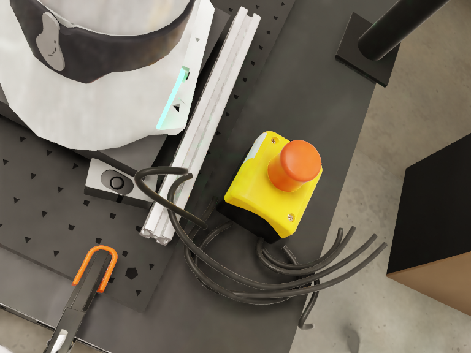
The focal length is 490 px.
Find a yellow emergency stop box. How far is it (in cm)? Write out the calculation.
Position in the image: (289, 171)
Opposite edges: (274, 186), (314, 147)
Size in pixels = √((314 - 274)² + (186 - 147)²) = 56 px
Actual size ≈ 5.0 cm
Depth = focal length · actual size / size in pixels = 490 · 5.0 / 56 = 43.8 cm
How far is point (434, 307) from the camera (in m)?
1.616
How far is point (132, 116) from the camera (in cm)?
38.9
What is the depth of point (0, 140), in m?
0.424
